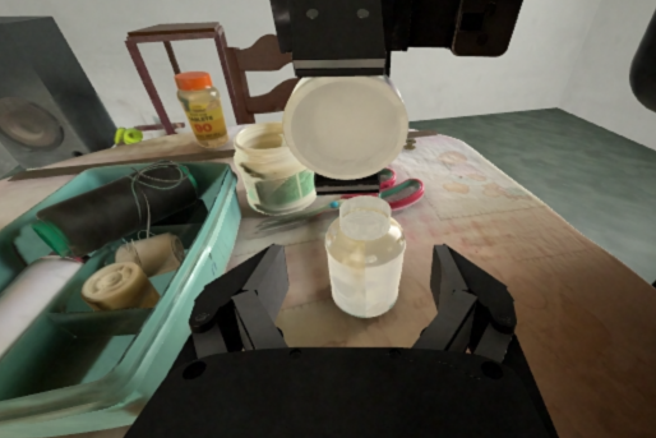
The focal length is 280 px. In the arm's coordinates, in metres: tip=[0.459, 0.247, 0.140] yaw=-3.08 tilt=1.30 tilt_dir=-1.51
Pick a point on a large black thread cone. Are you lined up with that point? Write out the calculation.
Large black thread cone: pixel (64, 220)
Going straight down, the gripper lands at: (362, 342)
Error right in the image ≈ -0.225 m
Error up in the image ≈ 0.054 m
Image right, in the arm's axes = (cos(yaw), sin(yaw)) = (cos(-3.08), sin(-3.08)) = (-0.998, -0.062)
Image up, in the arm's axes = (-sin(yaw), cos(yaw)) = (0.062, -0.998)
Move = error right * image right + error up * image up = -0.225 * (-0.998, -0.062) + 0.054 * (0.062, -0.998) = (0.228, -0.040) m
Target = tip + move = (0.459, 0.247) + (0.228, -0.040) = (0.687, 0.207) m
Distance to move = sqrt(0.228^2 + (-0.040)^2) = 0.231 m
Lined up (within 0.02 m)? 0.231 >= 0.02, so no
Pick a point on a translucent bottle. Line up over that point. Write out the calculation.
Translucent bottle: pixel (378, 266)
Going straight down, the gripper lands at: (362, 342)
Error right in the image ≈ 0.011 m
Error up in the image ≈ 0.017 m
Image right, in the arm's axes = (cos(yaw), sin(yaw)) = (cos(-3.08), sin(-3.08)) = (-0.998, -0.062)
Image up, in the arm's axes = (-sin(yaw), cos(yaw)) = (0.062, -0.998)
Move = error right * image right + error up * image up = 0.011 * (-0.998, -0.062) + 0.017 * (0.062, -0.998) = (-0.010, -0.018) m
Target = tip + move = (0.459, 0.247) + (-0.010, -0.018) = (0.449, 0.229) m
Distance to move = sqrt((-0.010)^2 + (-0.018)^2) = 0.021 m
Already lined up (within 0.02 m)? 0.021 >= 0.02, so no
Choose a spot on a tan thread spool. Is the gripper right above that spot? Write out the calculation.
Tan thread spool: pixel (123, 287)
Going straight down, the gripper lands at: (362, 342)
Error right in the image ≈ -0.169 m
Error up in the image ≈ 0.014 m
Image right, in the arm's axes = (cos(yaw), sin(yaw)) = (cos(-3.08), sin(-3.08)) = (-0.998, -0.062)
Image up, in the arm's axes = (-sin(yaw), cos(yaw)) = (0.062, -0.998)
Move = error right * image right + error up * image up = -0.169 * (-0.998, -0.062) + 0.014 * (0.062, -0.998) = (0.170, -0.003) m
Target = tip + move = (0.459, 0.247) + (0.170, -0.003) = (0.629, 0.244) m
Distance to move = sqrt(0.170^2 + (-0.003)^2) = 0.170 m
Lined up (within 0.02 m)? 0.170 >= 0.02, so no
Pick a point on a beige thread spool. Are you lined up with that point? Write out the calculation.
Beige thread spool: pixel (160, 256)
Going straight down, the gripper lands at: (362, 342)
Error right in the image ≈ -0.177 m
Error up in the image ≈ 0.059 m
Image right, in the arm's axes = (cos(yaw), sin(yaw)) = (cos(-3.08), sin(-3.08)) = (-0.998, -0.062)
Image up, in the arm's axes = (-sin(yaw), cos(yaw)) = (0.062, -0.998)
Move = error right * image right + error up * image up = -0.177 * (-0.998, -0.062) + 0.059 * (0.062, -0.998) = (0.180, -0.048) m
Target = tip + move = (0.459, 0.247) + (0.180, -0.048) = (0.639, 0.199) m
Distance to move = sqrt(0.180^2 + (-0.048)^2) = 0.186 m
Lined up (within 0.02 m)? 0.186 >= 0.02, so no
